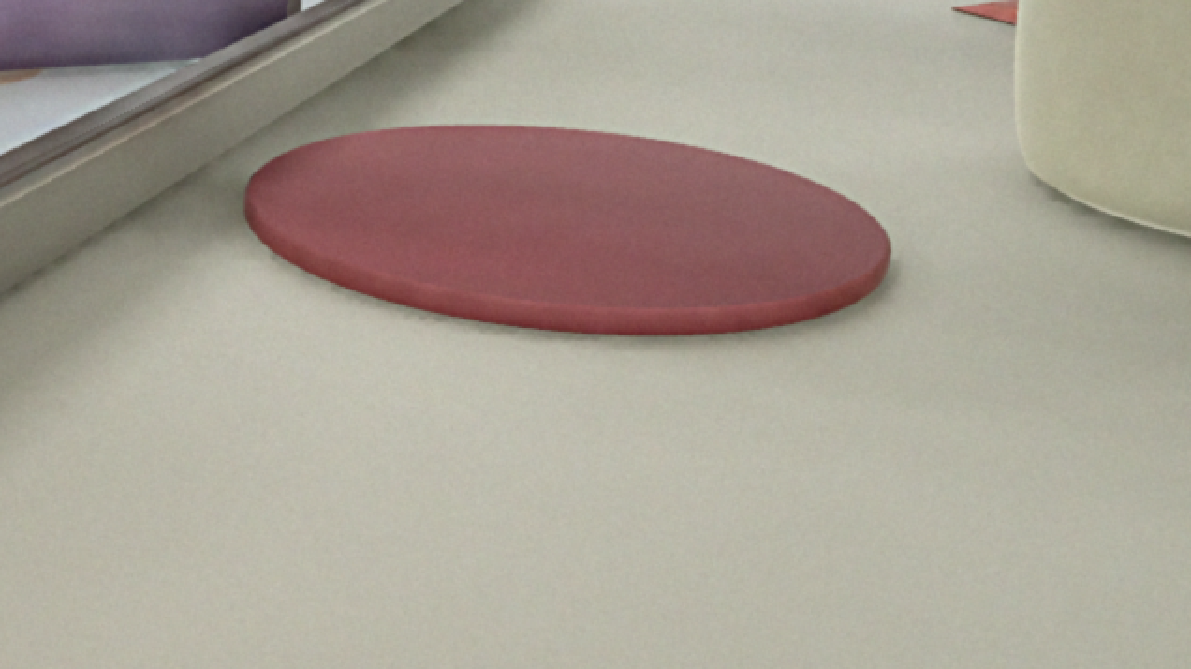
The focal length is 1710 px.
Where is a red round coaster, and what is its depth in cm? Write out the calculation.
Location: (656, 207)
Edges: (243, 200), (889, 259)
Size in the image = sqrt((889 - 243)^2 + (259 - 200)^2) = 649 px
True size ≈ 8.7 cm
Distance = focal length * true size / size in the image = 1710 * 8.7 / 649 = 22.9 cm
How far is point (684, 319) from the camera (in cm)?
20.1
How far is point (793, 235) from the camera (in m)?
0.233
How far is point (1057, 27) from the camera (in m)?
0.265
